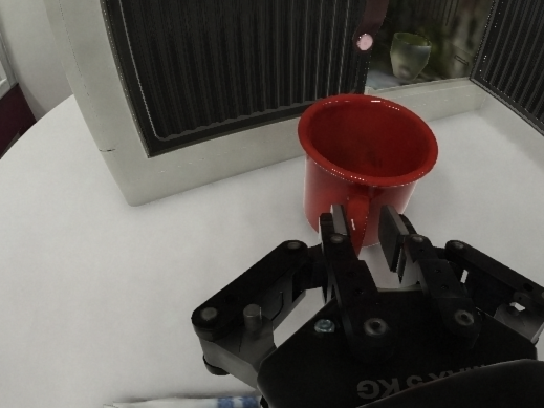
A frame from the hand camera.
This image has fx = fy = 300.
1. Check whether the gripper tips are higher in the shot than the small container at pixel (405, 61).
no
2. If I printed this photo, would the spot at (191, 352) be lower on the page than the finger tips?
yes
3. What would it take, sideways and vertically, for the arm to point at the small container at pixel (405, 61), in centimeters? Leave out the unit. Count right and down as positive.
11, -11
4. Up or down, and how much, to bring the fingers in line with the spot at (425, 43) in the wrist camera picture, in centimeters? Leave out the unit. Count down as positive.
-14
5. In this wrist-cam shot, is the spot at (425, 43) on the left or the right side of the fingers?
right
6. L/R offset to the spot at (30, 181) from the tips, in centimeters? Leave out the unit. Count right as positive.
-35
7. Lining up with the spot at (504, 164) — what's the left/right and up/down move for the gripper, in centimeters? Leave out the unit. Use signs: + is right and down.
20, 0
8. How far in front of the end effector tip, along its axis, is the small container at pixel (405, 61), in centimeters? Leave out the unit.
25
